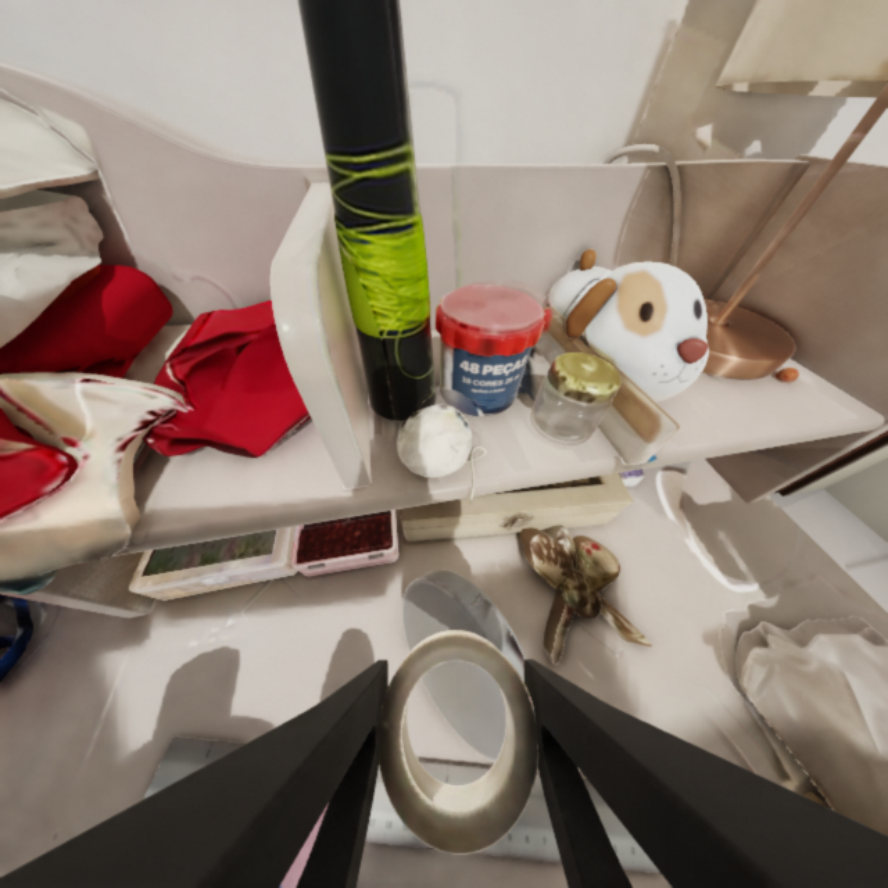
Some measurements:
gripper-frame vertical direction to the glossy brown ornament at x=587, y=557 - Down
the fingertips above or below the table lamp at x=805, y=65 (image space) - Below
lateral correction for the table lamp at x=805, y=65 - Right
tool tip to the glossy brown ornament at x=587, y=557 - 22.1 centimeters
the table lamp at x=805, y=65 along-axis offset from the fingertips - 3.4 centimeters
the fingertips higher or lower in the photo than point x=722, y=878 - Higher
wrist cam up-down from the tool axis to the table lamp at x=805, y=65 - Up 24.7 centimeters
